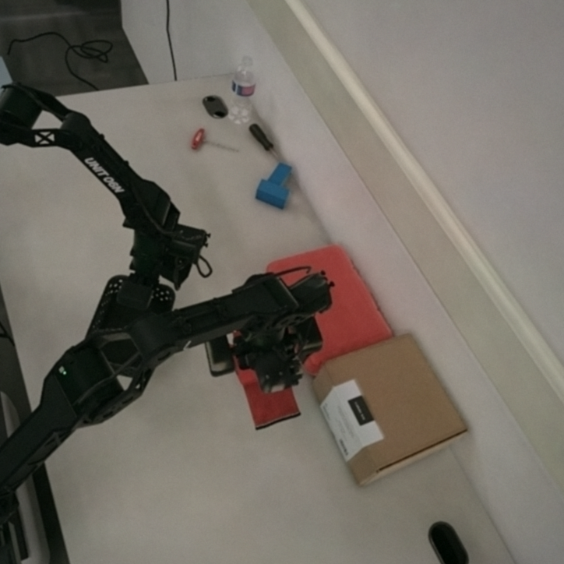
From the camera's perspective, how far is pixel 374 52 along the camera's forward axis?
1090 mm

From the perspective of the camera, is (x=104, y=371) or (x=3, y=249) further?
(x=3, y=249)

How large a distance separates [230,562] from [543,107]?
3.006 feet

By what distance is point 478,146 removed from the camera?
0.91 meters

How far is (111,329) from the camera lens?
62.9cm

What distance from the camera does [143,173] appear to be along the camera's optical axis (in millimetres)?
1458

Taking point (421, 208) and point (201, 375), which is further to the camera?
point (201, 375)

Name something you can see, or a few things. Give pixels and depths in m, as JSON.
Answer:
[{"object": "blue block", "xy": [274, 197], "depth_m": 1.453}, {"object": "brown cardboard box", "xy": [419, 419], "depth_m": 1.118}, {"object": "clear water bottle", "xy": [241, 107], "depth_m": 1.562}]

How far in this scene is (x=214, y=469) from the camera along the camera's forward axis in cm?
110.2

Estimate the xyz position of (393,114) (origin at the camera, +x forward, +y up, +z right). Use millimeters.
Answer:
(1089, 325, 215)

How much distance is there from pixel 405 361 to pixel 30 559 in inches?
41.69

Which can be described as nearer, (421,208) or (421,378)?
(421,208)

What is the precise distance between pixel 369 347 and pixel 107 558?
0.64m

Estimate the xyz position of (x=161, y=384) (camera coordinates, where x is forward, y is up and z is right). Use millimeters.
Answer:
(1172, -215, -253)

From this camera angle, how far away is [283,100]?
1.49m

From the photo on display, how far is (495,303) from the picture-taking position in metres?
0.92

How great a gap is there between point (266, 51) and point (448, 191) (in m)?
0.76

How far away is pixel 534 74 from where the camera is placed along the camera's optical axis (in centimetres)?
78.5
